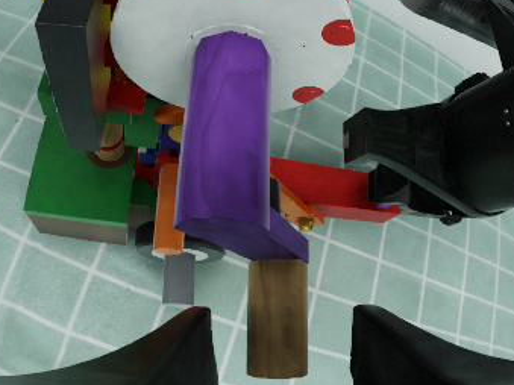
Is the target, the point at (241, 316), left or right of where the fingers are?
left
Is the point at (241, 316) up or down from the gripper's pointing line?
down
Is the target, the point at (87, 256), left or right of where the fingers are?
left
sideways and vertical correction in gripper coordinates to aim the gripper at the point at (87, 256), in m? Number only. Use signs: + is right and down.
[-0.114, 0.014]
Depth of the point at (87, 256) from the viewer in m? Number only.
0.221
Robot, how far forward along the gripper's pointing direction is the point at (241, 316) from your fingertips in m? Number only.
0.135
